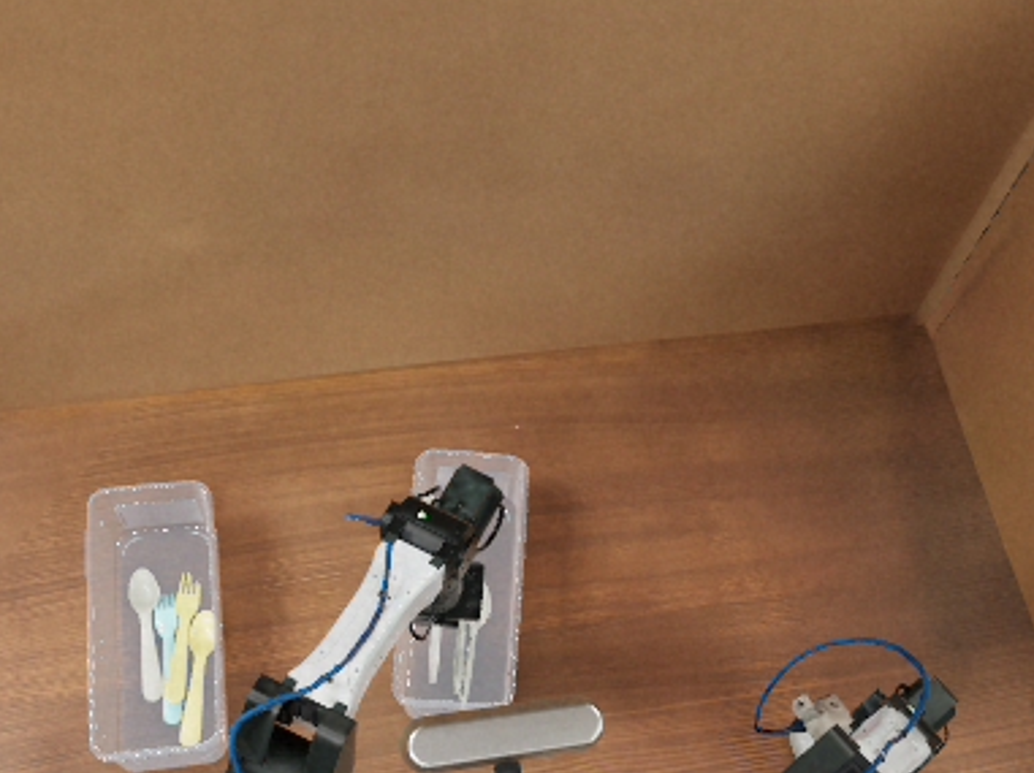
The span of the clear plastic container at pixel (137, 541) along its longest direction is 1.1 feet.
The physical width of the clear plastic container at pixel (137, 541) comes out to 0.5 feet.
